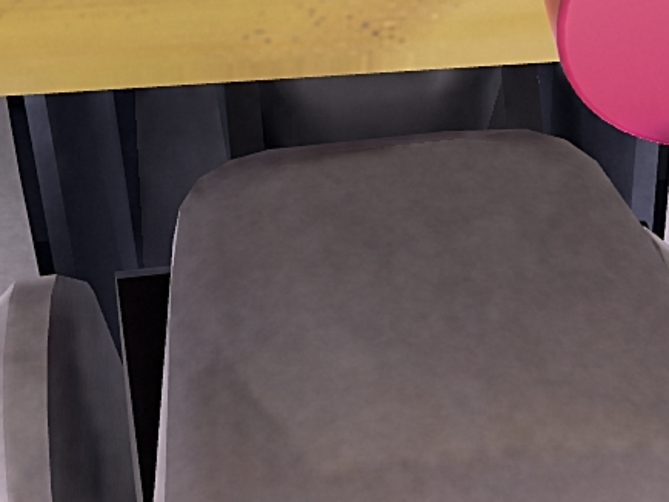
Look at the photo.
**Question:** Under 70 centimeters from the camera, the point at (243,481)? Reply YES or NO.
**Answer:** YES.

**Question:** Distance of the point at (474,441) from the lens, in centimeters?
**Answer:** 46.6 centimeters.

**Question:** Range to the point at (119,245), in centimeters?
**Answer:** 96.8 centimeters.

